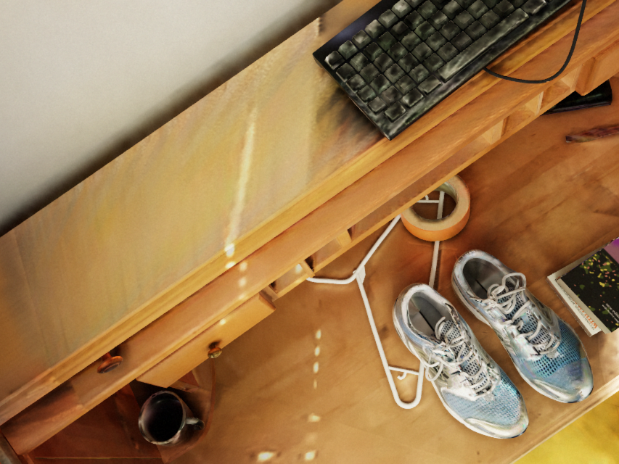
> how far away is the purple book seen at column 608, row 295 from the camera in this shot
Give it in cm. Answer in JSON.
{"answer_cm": 83.4}
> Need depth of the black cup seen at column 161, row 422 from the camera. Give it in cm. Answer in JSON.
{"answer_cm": 93.9}
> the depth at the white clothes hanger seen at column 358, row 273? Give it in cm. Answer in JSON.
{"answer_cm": 97.6}
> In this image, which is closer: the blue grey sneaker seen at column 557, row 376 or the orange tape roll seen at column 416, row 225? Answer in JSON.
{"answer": "blue grey sneaker"}
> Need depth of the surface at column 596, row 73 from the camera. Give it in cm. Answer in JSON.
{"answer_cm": 79.9}
